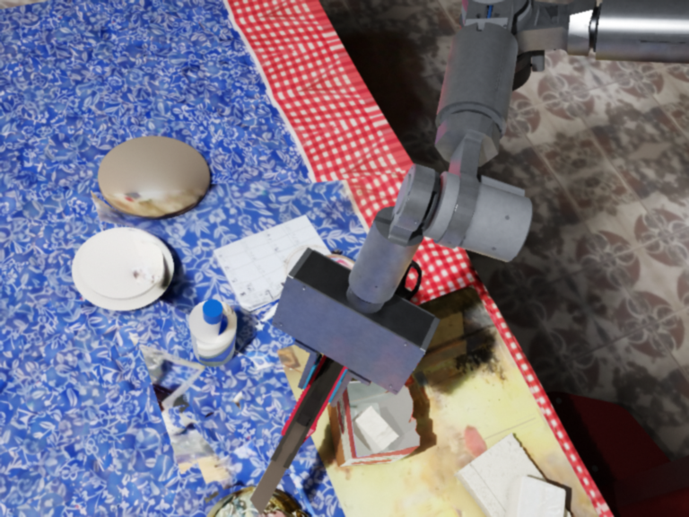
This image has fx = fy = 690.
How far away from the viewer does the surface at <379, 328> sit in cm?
62.9 cm

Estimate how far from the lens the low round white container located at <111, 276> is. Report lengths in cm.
94.7 cm

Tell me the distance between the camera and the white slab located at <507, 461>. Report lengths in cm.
92.2 cm

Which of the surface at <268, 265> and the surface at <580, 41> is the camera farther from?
the surface at <268, 265>

